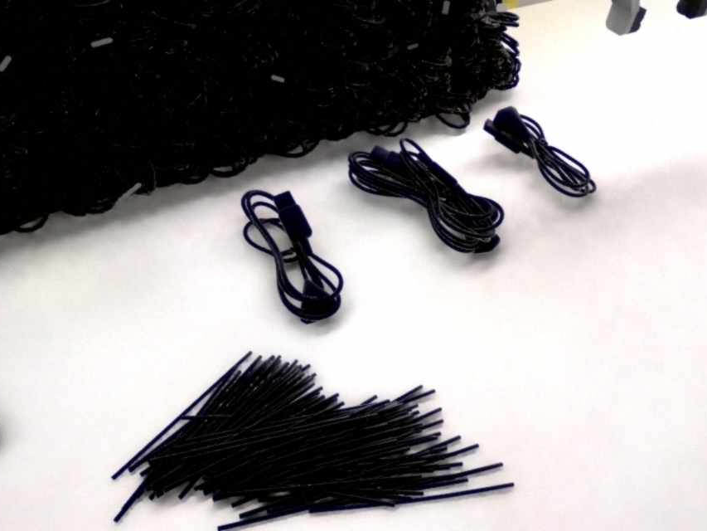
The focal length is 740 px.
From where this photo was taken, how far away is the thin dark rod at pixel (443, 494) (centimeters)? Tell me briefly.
Close to 35.7 centimetres.
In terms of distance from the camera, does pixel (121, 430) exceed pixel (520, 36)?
no
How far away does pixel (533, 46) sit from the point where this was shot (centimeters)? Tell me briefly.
74.6 centimetres.
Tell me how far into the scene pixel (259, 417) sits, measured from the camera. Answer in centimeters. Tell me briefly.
Roughly 37.5 centimetres.
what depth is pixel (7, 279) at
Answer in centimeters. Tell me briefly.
Depth: 43.3 centimetres.
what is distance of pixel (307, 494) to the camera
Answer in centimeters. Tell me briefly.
Somewhere near 34.9 centimetres.
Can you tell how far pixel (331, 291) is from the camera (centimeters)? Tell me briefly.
Depth: 45.5 centimetres.
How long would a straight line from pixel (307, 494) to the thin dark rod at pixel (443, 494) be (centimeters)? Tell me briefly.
6.6 centimetres
